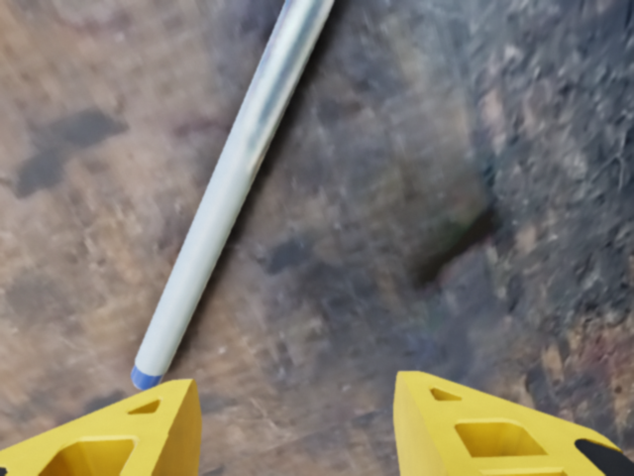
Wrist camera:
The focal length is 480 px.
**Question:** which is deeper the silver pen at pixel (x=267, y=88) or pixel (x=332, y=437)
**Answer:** Pixel (x=332, y=437)

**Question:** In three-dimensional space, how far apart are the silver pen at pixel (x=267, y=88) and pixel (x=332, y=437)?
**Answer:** 114 millimetres

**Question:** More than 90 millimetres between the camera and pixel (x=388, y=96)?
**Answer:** Yes

